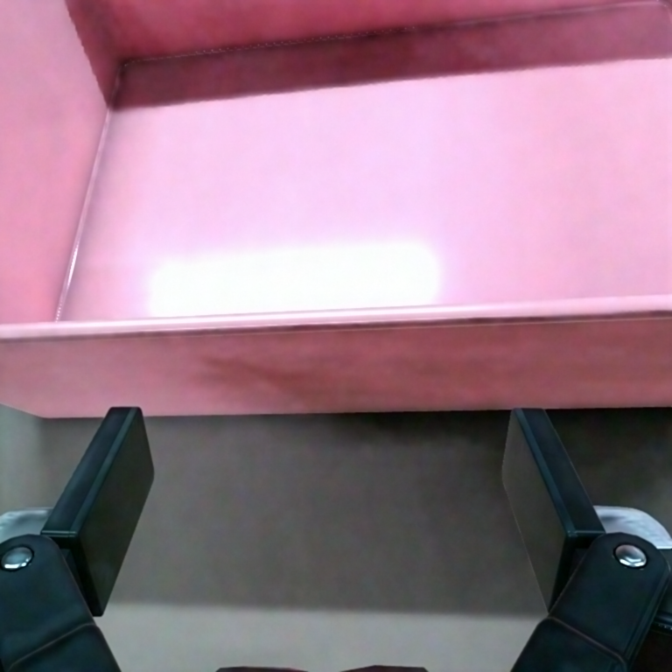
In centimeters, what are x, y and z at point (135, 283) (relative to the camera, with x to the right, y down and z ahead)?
(-9.4, -2.5, 27.8)

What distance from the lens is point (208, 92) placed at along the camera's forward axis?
0.325 meters

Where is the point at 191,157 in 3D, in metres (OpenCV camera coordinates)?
(-0.075, -0.092, 0.306)

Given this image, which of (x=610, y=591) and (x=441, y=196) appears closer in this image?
(x=610, y=591)

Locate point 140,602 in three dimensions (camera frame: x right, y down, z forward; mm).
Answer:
(-72, 99, 220)

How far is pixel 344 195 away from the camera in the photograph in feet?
0.918

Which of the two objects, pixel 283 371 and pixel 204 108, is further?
pixel 204 108

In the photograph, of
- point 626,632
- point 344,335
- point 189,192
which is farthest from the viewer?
point 189,192

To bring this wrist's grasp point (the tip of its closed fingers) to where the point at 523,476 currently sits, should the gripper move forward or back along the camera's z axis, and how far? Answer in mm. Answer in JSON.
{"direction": "back", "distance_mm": 24}

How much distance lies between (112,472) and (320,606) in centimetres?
12.1

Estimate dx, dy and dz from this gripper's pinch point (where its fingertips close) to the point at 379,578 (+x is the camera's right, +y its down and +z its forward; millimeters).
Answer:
(17, 67, 61)

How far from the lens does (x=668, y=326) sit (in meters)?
0.144

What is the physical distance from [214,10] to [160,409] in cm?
22.0

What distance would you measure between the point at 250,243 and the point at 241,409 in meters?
0.084

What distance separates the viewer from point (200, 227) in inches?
11.24

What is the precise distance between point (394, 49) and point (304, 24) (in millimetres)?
51

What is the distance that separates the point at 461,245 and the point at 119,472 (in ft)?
0.598

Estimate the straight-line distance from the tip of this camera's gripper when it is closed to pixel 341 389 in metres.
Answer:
0.053

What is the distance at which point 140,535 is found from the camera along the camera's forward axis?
231 mm

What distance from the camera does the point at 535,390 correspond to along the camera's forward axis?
0.200 metres

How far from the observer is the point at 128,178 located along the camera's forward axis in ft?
1.007

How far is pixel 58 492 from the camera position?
24.3cm

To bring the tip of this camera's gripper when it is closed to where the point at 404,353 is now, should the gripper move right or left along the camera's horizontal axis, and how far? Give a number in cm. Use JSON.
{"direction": "right", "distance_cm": 2.1}

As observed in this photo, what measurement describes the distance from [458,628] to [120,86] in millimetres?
323

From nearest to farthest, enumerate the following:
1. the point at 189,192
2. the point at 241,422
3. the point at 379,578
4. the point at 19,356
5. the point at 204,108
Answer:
the point at 19,356
the point at 379,578
the point at 241,422
the point at 189,192
the point at 204,108

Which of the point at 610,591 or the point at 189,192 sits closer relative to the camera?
the point at 610,591

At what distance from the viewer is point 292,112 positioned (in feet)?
1.011
